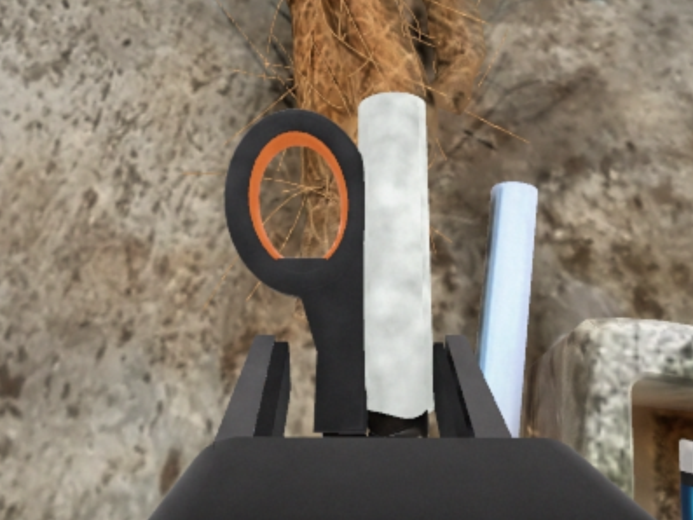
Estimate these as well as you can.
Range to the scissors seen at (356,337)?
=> 4.7 in.
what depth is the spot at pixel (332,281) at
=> 4.8 in.
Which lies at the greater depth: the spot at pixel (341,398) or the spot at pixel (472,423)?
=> The spot at pixel (341,398).
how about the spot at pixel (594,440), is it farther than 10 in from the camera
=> No.
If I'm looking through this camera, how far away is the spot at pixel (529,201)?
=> 9.1 in.
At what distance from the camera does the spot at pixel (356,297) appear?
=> 4.7 in.
